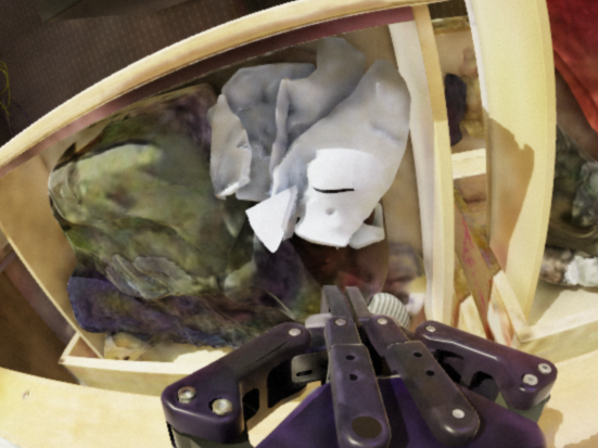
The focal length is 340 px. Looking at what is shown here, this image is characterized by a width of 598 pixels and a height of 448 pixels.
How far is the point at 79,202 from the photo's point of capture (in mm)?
263

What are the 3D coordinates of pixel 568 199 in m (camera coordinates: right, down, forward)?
(0.331, -0.033, 0.326)

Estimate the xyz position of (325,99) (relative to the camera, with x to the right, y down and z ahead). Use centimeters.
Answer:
(2.4, -11.3, 29.3)

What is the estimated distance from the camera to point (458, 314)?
1.254 feet

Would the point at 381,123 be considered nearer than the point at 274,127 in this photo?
Yes

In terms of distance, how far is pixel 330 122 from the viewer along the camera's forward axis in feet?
0.93

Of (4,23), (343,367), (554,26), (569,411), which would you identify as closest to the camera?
(343,367)

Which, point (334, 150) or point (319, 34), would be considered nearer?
point (319, 34)

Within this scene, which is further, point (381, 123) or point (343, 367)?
point (381, 123)

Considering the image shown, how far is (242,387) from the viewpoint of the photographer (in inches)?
3.46

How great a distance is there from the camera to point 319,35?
227mm

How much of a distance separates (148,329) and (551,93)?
2.138ft

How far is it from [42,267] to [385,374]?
1.818 ft

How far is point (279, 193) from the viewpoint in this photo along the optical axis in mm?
308

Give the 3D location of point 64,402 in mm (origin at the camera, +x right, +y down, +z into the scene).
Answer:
(-277, 213, 296)

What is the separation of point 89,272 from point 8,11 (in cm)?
117.7

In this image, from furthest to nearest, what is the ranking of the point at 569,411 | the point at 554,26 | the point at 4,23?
the point at 4,23, the point at 554,26, the point at 569,411

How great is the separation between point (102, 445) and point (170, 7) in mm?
1021

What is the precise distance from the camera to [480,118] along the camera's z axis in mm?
790

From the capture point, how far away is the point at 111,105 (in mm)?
267

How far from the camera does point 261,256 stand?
365 mm

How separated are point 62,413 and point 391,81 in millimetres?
490

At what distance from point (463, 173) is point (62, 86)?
1.26 meters
